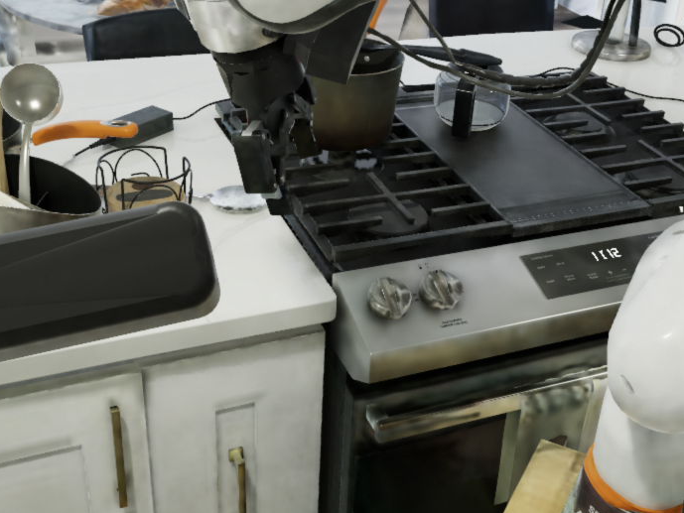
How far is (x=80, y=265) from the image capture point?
9.55 inches

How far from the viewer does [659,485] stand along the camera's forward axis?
82.2cm

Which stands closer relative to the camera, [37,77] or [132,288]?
[132,288]

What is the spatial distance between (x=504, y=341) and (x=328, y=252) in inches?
9.83

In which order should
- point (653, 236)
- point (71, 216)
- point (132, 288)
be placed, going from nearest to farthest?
point (132, 288), point (71, 216), point (653, 236)

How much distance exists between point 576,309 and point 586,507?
332mm

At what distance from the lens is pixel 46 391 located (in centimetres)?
104.8

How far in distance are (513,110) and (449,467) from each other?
657 mm

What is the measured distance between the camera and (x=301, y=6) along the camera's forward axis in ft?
2.043

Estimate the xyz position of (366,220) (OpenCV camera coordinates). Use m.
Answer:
(0.033, -0.048, 1.226)

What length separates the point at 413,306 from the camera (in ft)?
3.702

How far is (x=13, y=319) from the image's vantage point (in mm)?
239

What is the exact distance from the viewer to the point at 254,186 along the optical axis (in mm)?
815

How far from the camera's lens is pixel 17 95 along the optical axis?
109.3 centimetres

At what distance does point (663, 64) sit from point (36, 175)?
1410 mm

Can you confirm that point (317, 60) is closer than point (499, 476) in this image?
Yes

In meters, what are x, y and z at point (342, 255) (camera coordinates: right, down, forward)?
(0.000, -0.001, 1.159)
